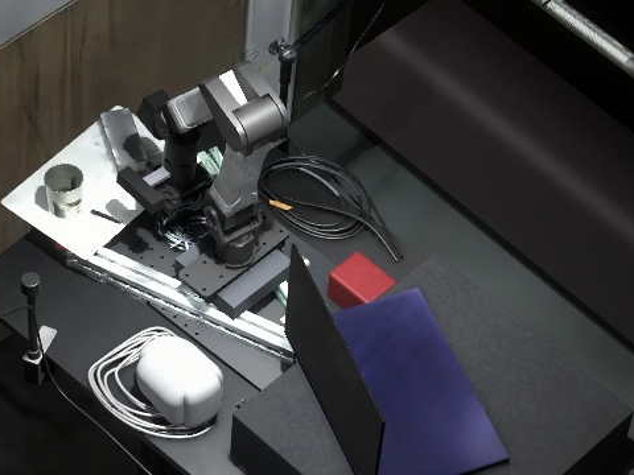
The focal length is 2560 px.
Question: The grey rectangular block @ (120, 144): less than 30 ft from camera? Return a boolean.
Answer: true

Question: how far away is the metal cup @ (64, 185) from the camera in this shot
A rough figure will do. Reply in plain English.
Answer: The metal cup @ (64, 185) is at a depth of 14 ft.

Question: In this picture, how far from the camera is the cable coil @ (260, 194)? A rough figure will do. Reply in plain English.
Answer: The camera is separated from the cable coil @ (260, 194) by 15 ft.

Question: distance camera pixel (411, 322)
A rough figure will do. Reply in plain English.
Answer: Pixel (411, 322) sits 14 ft from the camera.

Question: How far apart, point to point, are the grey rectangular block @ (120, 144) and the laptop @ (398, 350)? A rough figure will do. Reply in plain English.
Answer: Taking depth into account, the grey rectangular block @ (120, 144) and the laptop @ (398, 350) are 2 ft apart.

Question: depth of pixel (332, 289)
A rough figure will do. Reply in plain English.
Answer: From the lens, pixel (332, 289) is about 14 ft away.

